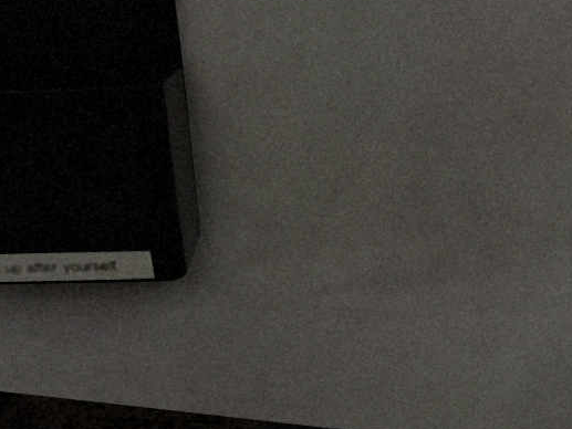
Query: How far away from the viewer does the spot at pixel <521, 85> sit, in cm?
Result: 20.4cm
Query: Let me know the depth of the spot at pixel <13, 403>. In cm, please.
Result: 128.5cm
Query: Is the spot at pixel <246, 331> nearer to the point the photo was taken from than the spot at pixel <54, 255>?
Result: no
